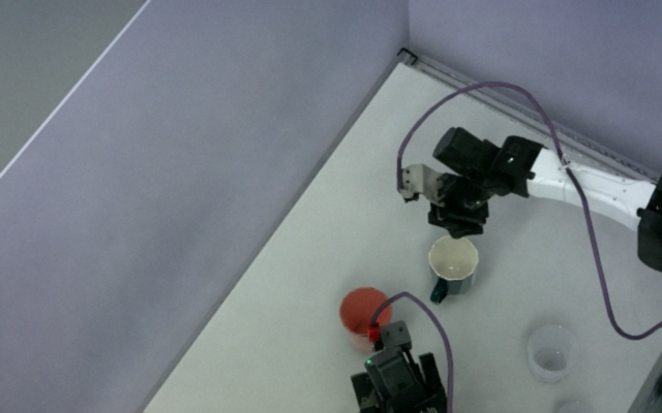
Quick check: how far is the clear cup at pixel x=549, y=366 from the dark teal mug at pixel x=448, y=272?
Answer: 0.25 m
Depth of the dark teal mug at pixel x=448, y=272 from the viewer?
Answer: 2.23 m
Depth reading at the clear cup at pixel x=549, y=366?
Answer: 2.14 m
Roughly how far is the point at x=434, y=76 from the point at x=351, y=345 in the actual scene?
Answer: 0.58 m
